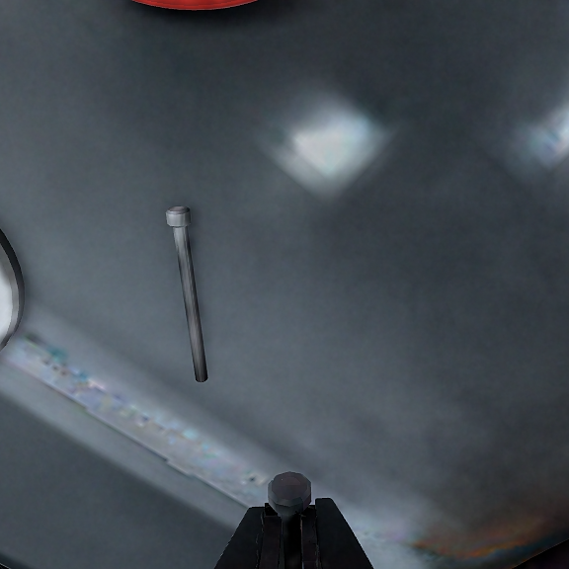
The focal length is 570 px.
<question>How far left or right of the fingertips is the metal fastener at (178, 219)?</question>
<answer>0.7 in to the left</answer>
